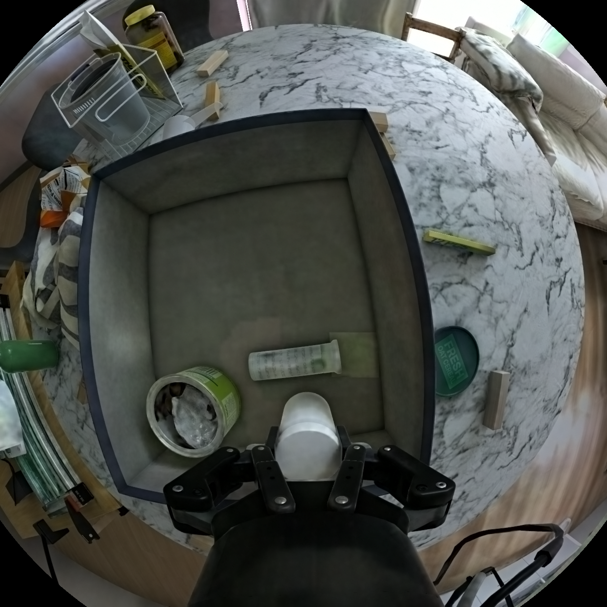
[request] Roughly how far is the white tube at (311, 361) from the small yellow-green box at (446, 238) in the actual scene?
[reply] 205 mm
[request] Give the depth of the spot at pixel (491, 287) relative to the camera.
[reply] 270 mm
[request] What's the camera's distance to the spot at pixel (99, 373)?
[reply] 176 mm
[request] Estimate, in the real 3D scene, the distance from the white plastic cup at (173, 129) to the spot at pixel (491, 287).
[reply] 459 mm
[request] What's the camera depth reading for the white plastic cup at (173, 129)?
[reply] 250 mm
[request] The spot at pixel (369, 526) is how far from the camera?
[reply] 52 mm
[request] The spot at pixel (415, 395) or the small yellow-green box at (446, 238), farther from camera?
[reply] The small yellow-green box at (446, 238)
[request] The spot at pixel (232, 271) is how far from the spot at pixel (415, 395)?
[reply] 219 mm
